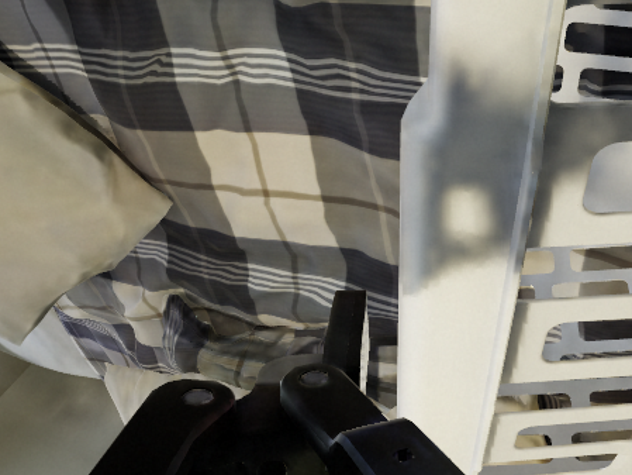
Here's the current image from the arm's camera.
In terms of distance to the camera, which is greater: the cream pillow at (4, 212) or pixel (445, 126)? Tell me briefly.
the cream pillow at (4, 212)

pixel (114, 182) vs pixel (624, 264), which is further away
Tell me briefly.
Probably pixel (114, 182).

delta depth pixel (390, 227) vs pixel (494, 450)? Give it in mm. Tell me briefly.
Looks like 521 millimetres.

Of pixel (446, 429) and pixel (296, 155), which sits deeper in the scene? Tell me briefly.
pixel (296, 155)

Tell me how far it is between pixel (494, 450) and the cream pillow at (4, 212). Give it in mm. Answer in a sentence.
I'd say 853 millimetres.

